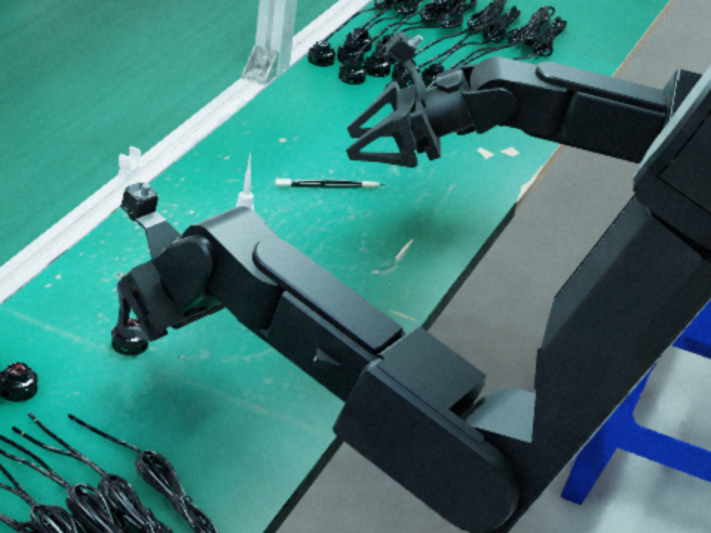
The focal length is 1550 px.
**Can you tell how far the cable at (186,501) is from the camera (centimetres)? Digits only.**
138

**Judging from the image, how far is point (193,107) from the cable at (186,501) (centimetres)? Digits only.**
79

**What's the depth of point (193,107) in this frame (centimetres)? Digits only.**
205

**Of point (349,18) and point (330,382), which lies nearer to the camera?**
point (330,382)

